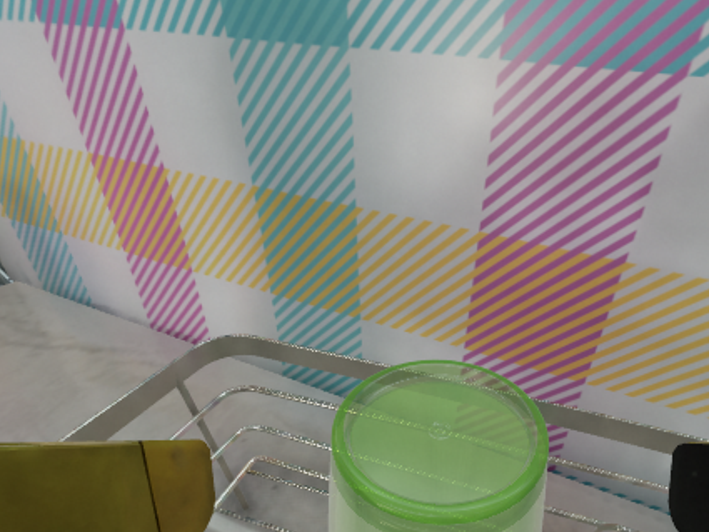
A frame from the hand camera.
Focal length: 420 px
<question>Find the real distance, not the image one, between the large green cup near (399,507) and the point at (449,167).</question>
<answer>0.211 m</answer>
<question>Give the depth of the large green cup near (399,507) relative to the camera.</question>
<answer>0.083 m</answer>
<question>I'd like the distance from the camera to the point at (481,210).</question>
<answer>0.253 m</answer>
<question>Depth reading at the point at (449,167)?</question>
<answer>0.257 m</answer>
